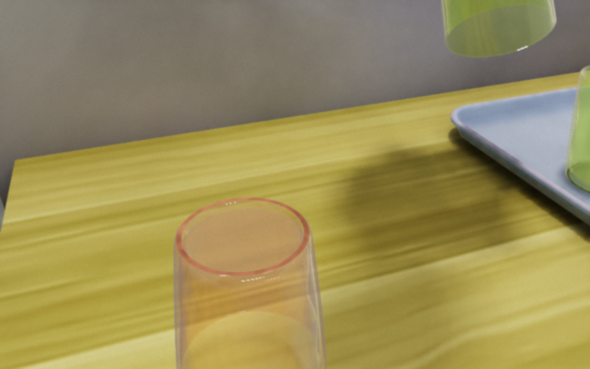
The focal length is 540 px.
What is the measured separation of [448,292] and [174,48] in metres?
0.290

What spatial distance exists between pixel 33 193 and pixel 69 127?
0.073 meters

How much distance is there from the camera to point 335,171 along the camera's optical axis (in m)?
0.423

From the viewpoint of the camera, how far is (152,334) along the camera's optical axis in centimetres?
27.9

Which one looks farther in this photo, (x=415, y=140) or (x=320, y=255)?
(x=415, y=140)

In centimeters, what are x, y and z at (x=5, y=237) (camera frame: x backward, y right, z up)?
(-35.1, -18.7, -3.5)

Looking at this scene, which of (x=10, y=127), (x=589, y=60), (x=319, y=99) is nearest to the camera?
(x=10, y=127)

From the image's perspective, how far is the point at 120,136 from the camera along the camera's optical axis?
467mm

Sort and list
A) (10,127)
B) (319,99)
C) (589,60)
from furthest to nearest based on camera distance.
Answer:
1. (589,60)
2. (319,99)
3. (10,127)

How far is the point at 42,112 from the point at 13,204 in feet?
0.283

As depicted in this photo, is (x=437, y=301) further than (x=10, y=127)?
No

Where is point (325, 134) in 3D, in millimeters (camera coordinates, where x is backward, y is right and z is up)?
(-480, 27, 45)

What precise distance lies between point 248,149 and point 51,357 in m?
0.236

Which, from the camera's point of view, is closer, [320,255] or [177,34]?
[320,255]

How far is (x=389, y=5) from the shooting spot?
0.493 metres

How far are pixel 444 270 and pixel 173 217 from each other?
0.181 m

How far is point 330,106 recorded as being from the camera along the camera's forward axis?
52.5 centimetres

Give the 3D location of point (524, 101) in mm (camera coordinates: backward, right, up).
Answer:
(-498, 210, 76)

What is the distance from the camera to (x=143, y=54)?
439mm

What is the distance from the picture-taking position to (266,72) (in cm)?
48.4

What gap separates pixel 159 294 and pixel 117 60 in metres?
0.218

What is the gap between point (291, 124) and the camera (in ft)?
1.633

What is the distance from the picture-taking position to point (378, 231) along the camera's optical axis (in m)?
0.353
